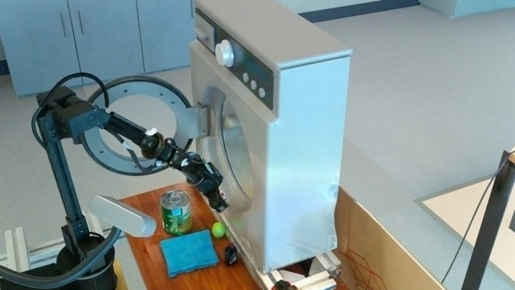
Prompt: Please work out how wide the blue folded cloth is.
Response: 4.1 inches

Prompt: The small black bottle seen at 231,259 and the white washing machine dial: which of them is farther from the lens?
Response: The small black bottle

Prompt: what depth is the grey washing machine seen at 294,95 at
Response: 33.8 inches

